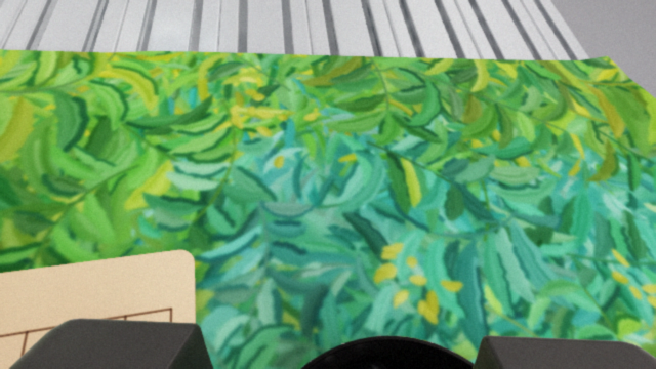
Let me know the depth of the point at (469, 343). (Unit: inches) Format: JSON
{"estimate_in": 8.3}

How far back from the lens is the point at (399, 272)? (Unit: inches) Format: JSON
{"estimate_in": 9.0}

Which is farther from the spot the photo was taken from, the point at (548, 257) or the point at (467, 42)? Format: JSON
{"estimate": "point at (467, 42)"}

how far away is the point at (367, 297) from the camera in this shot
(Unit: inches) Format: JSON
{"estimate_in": 8.5}

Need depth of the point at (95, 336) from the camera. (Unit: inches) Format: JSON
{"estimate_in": 1.8}

